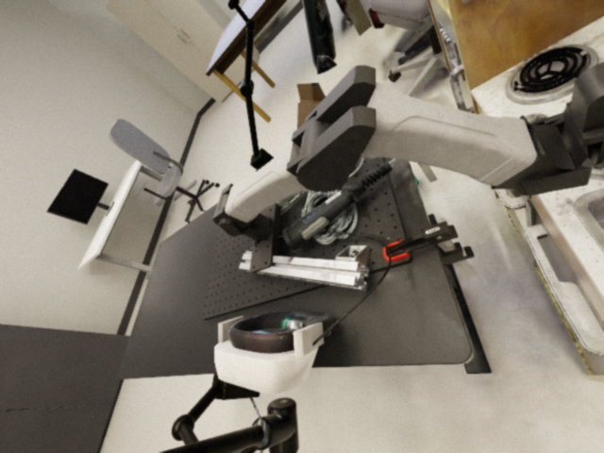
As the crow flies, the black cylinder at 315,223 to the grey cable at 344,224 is six centimetres.
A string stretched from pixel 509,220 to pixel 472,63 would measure sixty-four centimetres.
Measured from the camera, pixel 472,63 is fifty-five centimetres away.
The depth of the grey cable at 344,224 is forty-eight centimetres.
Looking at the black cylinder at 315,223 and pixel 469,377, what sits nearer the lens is the black cylinder at 315,223.
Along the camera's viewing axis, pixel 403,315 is thirty-seven centimetres out.
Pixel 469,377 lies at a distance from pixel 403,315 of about seventy-one centimetres.
